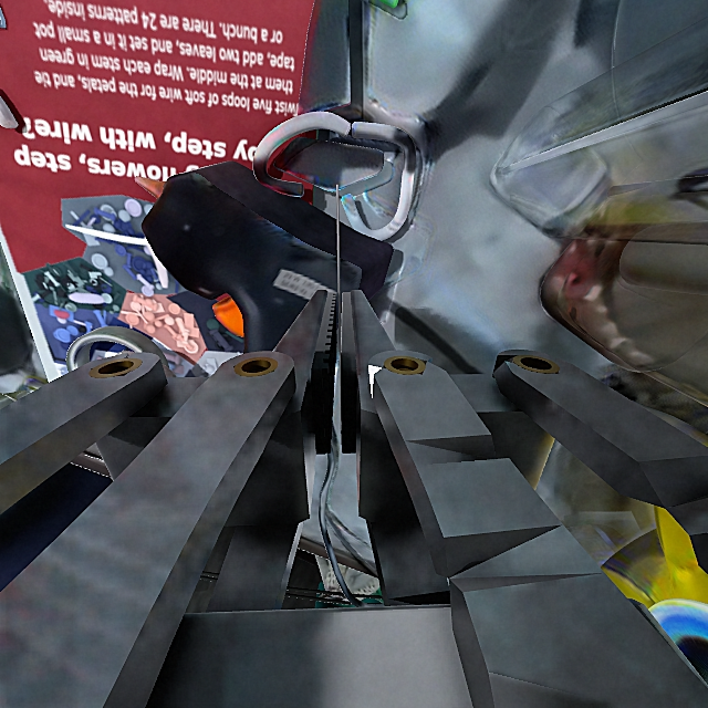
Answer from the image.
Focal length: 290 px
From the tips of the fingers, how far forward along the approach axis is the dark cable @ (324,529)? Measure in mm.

53 millimetres

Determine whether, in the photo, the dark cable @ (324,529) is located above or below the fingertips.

Below

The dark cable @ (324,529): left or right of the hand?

Left

